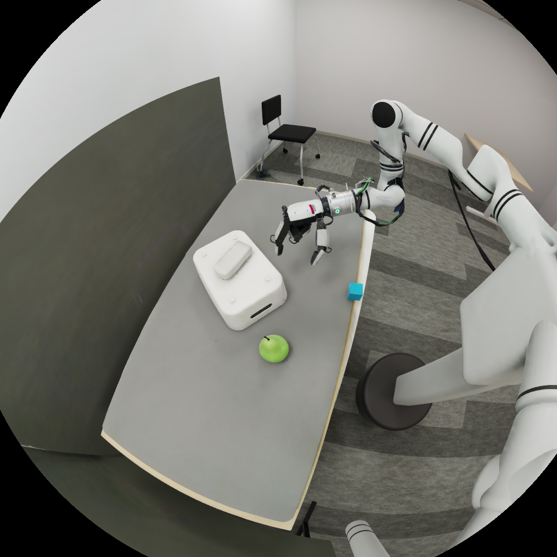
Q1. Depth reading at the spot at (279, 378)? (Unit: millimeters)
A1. 536 millimetres

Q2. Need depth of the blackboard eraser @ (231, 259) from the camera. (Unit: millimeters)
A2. 590 millimetres

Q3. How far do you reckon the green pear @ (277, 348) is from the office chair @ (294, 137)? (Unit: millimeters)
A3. 2168 millimetres

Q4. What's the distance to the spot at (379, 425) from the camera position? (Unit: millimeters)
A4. 883 millimetres

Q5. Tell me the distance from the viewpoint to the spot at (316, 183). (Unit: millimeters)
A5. 2268 millimetres

